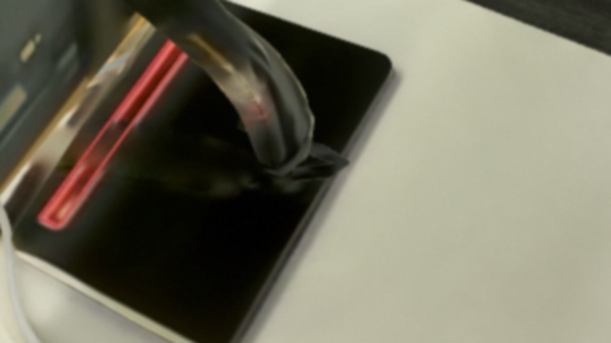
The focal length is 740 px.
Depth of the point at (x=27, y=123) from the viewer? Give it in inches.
13.7 inches

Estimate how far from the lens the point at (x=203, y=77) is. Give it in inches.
19.4 inches

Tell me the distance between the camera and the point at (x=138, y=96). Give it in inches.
19.3 inches

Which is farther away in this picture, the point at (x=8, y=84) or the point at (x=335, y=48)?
the point at (x=335, y=48)

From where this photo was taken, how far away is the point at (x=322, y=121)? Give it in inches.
18.5 inches

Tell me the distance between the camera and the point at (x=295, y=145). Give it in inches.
16.1 inches

